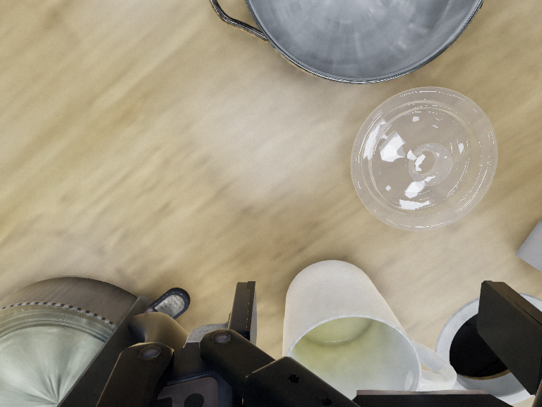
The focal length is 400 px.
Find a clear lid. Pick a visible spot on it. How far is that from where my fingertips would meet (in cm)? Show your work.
Where the fingertips would meet: at (359, 289), depth ≈ 16.9 cm
Clear lid: at (449, 144), depth ≈ 25.3 cm
Ahead = object depth - fingertip depth = 25.3 - 16.9 = 8.4 cm
Right of the fingertips ≈ 7.5 cm
Down from the fingertips ≈ -7.3 cm
Straight-line distance = sqrt(ahead^2 + right^2 + down^2) = sqrt(8.4^2 + 7.5^2 + (-7.3)^2) = 13.4 cm
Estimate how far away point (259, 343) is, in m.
0.298
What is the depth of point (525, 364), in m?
0.125
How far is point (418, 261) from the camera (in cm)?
28.1
